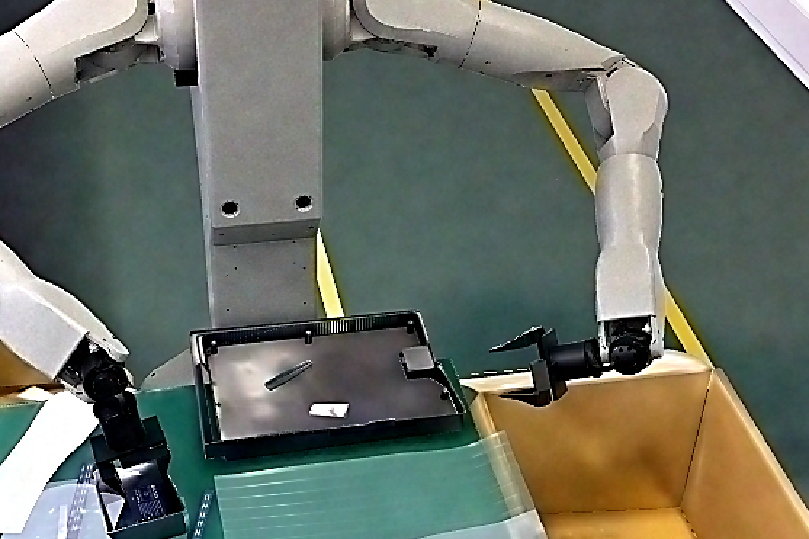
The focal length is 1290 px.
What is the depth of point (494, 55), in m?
2.044
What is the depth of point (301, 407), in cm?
216.3
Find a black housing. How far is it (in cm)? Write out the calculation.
Pixel: (398, 394)
Edges: (196, 397), (442, 367)
Span in the image = sqrt((442 - 196)^2 + (397 - 367)^2) = 248 px
Physical span: about 42.3 cm
Depth = focal length * physical span / span in the image = 1290 * 42.3 / 248 = 220.0 cm
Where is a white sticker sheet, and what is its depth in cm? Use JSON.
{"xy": [16, 501], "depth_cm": 194.1}
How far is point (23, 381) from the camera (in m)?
2.750
